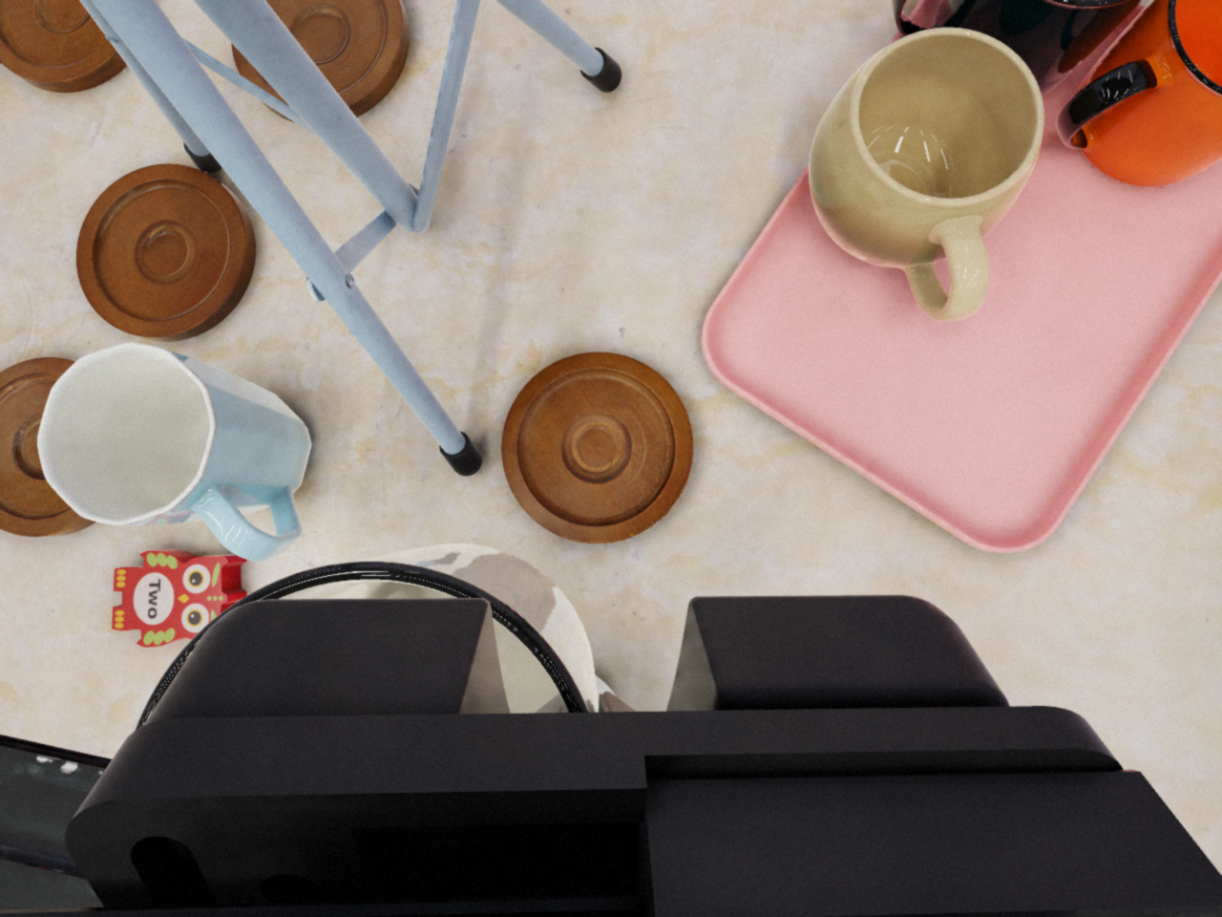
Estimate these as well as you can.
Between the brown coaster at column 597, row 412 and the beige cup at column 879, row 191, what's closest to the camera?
the beige cup
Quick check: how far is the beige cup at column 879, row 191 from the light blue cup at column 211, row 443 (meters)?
around 0.324 m
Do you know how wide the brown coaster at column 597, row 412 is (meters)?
around 0.110 m
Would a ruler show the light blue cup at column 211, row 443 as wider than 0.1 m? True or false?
false
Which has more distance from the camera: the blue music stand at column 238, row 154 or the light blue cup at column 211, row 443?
the light blue cup
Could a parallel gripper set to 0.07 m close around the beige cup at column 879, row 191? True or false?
false
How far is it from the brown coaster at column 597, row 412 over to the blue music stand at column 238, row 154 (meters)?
around 0.226 m
